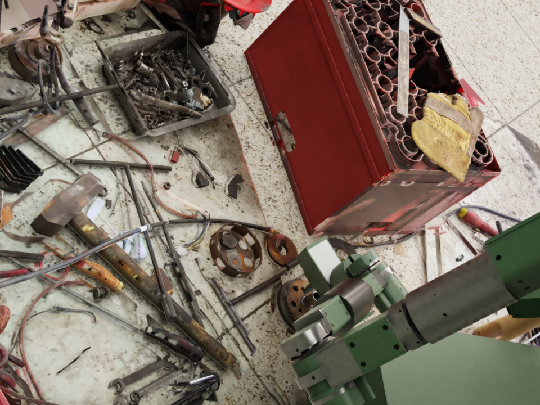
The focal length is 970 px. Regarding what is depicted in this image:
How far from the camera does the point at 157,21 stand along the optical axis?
77.23 inches

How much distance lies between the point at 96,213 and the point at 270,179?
16.53 inches

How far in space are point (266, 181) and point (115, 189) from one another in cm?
35.2

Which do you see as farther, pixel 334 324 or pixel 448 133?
pixel 448 133

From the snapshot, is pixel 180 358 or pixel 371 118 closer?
pixel 180 358

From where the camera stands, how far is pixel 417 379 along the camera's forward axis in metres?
1.540

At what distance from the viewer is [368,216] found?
192.6 cm

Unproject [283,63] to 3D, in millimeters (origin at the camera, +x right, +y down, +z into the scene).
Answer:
(28, -282, 1975)

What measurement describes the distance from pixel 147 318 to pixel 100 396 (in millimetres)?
169

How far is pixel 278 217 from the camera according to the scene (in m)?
1.892

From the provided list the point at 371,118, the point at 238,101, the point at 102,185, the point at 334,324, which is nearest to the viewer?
the point at 334,324

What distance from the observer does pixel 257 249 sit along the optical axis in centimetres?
179.7

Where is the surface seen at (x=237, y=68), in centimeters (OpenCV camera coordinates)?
(-6.8, -28.0, 203.6)

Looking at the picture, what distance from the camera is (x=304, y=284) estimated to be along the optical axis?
71.61 inches

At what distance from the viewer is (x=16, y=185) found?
5.114 feet

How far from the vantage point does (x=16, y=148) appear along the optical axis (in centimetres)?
161.0

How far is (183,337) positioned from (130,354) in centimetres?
9.3
